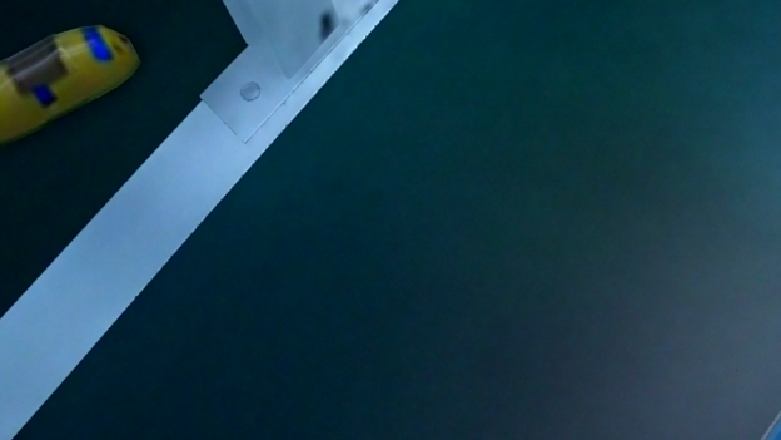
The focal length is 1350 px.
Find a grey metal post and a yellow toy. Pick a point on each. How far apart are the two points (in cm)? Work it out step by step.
Grey metal post: pixel (309, 15), depth ~ 70.5 cm
Yellow toy: pixel (20, 93), depth ~ 71.5 cm
Offset across the image ~ 16.0 cm
Depth offset = 71.5 - 70.5 = 1.0 cm
Distance = sqrt(offset across the image**2 + depth offset**2) = sqrt(16.0**2 + 1.0**2) = 16.0 cm
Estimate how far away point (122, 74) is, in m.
0.74
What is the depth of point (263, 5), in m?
0.66
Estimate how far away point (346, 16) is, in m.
0.74
